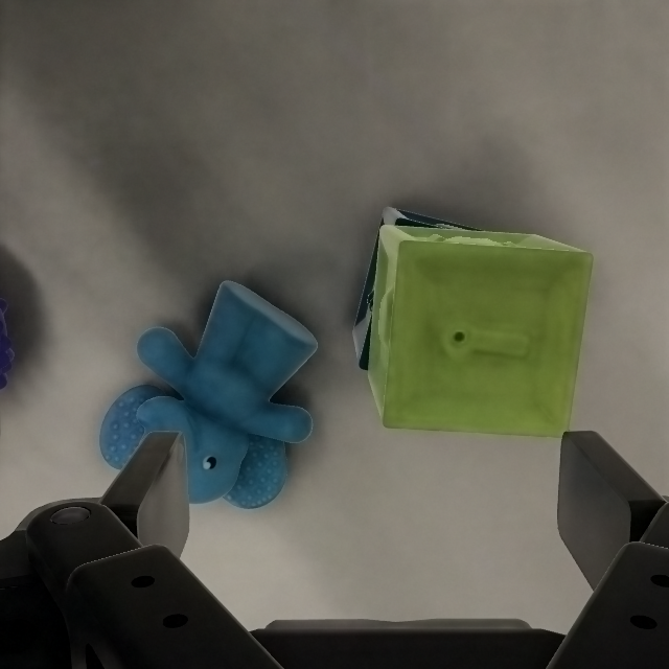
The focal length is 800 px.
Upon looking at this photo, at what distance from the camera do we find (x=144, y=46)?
0.996 feet

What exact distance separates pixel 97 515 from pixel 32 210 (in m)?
0.24

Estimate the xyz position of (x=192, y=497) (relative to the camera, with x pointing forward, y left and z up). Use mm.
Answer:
(313, 55, -63)

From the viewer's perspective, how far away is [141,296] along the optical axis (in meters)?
0.33

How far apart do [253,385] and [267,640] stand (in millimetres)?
225

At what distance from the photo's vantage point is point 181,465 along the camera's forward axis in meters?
0.15

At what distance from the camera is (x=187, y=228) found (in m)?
0.32

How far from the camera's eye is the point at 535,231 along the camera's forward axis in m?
0.32

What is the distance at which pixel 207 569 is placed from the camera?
1.156ft

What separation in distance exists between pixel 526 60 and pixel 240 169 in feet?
0.39

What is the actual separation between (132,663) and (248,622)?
30.5cm

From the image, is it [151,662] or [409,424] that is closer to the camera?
[151,662]

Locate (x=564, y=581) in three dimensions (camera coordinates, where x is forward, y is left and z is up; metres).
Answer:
(0.359, -0.103, -0.111)

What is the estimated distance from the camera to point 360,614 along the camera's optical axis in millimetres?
360

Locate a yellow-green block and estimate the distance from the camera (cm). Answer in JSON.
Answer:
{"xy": [463, 344], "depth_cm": 22.3}

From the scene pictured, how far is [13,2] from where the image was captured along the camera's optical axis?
0.30 metres

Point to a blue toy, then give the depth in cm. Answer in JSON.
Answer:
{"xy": [268, 339], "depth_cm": 30.2}

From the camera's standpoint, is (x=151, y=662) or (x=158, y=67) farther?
(x=158, y=67)

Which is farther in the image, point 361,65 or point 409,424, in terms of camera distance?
point 361,65
